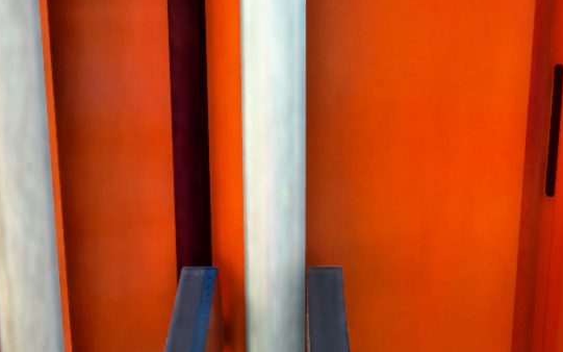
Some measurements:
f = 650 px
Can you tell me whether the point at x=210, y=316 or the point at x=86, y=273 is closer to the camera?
the point at x=210, y=316
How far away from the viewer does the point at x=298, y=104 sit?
12.0 cm
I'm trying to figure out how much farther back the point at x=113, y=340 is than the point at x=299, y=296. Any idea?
2.3 cm
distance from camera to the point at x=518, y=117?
16.4 cm
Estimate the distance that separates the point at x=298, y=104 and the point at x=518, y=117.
7.3 cm
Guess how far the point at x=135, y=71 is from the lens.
14.0 cm
